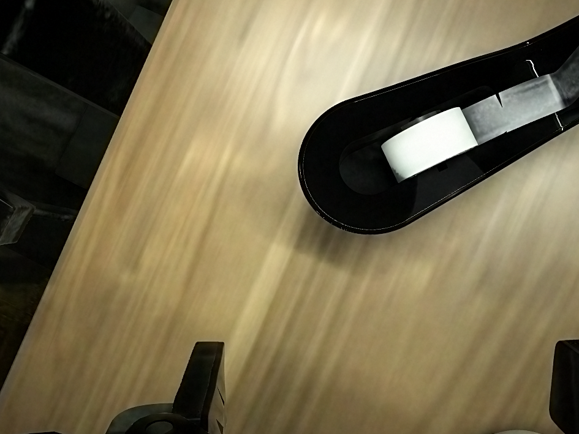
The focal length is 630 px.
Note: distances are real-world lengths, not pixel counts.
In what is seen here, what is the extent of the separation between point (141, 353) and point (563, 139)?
257mm

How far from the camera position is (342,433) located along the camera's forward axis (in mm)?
339

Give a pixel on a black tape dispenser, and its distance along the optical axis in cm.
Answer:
(403, 137), 28.2 cm

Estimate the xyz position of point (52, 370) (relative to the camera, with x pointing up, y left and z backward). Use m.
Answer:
(-0.087, 0.134, -0.353)

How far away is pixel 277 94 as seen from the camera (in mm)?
350

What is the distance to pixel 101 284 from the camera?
1.157 ft

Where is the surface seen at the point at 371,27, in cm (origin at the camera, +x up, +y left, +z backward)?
(10.4, -4.5, -34.8)

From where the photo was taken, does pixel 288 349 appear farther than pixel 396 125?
Yes

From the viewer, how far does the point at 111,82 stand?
2.106 ft

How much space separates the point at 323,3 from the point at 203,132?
98 mm

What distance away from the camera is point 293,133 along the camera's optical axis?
1.143 feet

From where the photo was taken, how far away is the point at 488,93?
302 millimetres

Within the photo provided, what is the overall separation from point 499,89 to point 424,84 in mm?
36

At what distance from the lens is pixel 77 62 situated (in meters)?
0.56

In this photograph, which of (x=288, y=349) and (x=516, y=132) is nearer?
(x=516, y=132)

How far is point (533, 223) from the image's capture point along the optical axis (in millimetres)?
337

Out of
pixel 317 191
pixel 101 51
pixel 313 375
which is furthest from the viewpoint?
pixel 101 51

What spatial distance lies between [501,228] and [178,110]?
0.19m
